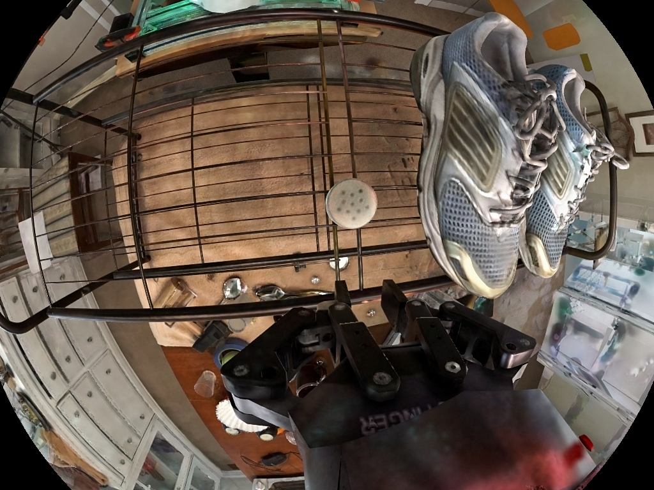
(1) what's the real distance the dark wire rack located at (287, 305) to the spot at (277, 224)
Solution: ~32.1 cm.
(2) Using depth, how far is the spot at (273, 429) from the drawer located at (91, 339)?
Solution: ~142.7 cm.
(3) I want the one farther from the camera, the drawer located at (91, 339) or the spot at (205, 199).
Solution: The drawer located at (91, 339).
